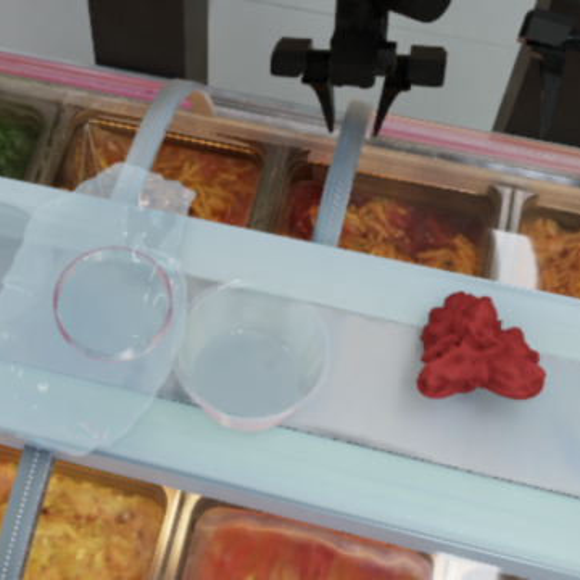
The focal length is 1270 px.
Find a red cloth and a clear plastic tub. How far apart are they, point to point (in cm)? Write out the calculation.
Red cloth: at (456, 347), depth ~ 112.0 cm
Clear plastic tub: at (265, 340), depth ~ 122.8 cm
Difference in the image plane ~ 15.5 cm
Depth difference = 122.8 - 112.0 = 10.8 cm
Distance = sqrt(difference in the image plane**2 + depth difference**2) = sqrt(15.5**2 + 10.8**2) = 18.9 cm
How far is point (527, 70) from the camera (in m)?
1.655
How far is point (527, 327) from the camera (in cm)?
121.6
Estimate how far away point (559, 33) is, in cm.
106.8
